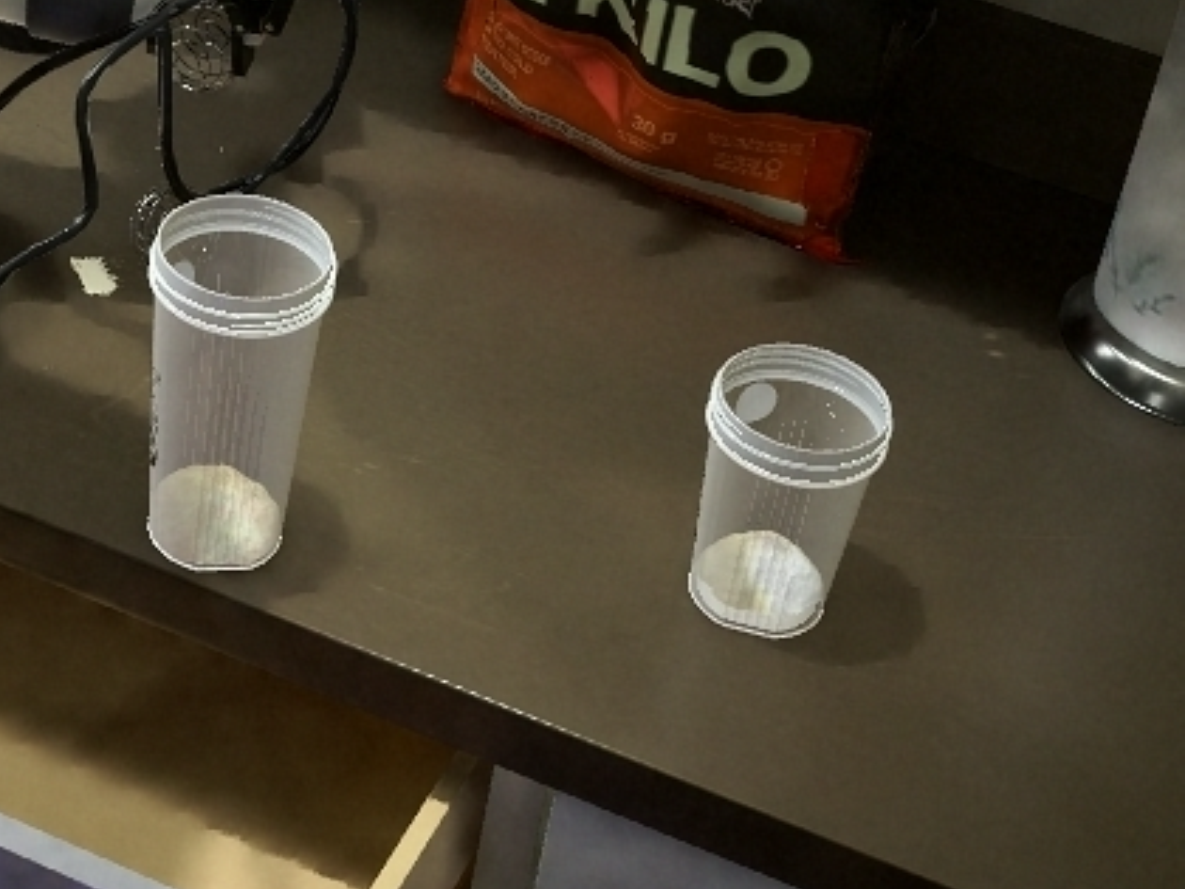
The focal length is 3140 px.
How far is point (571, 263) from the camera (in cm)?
188.0
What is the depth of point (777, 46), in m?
1.825
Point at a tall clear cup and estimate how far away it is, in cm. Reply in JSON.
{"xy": [235, 382], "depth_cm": 154.4}
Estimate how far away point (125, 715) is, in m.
1.778
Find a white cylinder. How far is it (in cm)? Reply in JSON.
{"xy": [1146, 390], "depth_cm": 181.5}
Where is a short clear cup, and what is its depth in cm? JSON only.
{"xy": [763, 574], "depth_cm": 160.1}
